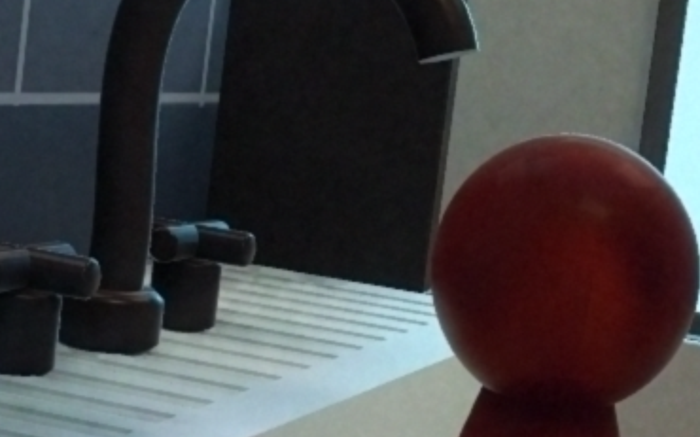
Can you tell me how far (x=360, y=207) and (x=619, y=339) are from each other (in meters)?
0.39

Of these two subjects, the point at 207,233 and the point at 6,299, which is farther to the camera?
the point at 207,233

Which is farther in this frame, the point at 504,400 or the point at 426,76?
the point at 426,76

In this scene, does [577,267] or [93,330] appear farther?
[93,330]

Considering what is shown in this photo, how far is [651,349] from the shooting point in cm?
20.3

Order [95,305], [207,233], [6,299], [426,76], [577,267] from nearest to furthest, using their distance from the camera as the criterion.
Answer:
[577,267], [6,299], [95,305], [207,233], [426,76]

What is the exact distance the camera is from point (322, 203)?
595 millimetres

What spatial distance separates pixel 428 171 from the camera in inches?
22.92

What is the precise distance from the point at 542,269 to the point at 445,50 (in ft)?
0.66

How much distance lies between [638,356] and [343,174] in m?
0.39

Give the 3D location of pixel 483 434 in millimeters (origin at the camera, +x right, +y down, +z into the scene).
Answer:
(15, 25, 210)

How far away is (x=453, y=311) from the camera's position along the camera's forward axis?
0.21 m

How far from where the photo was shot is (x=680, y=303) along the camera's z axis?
20.3 cm

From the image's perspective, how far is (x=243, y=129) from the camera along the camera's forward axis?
60.4 centimetres

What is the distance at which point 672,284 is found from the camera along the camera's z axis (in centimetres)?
20.2

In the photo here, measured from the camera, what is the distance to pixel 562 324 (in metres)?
0.20

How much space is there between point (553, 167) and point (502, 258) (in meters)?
0.01

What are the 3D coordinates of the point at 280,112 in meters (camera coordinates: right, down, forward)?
(-0.023, -0.035, 0.599)

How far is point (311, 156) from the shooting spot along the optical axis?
1.955ft

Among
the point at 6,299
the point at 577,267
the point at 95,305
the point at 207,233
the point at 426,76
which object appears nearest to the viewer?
the point at 577,267

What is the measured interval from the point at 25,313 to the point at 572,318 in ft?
0.68

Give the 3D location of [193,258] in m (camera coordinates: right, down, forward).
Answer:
(-0.040, 0.010, 0.468)
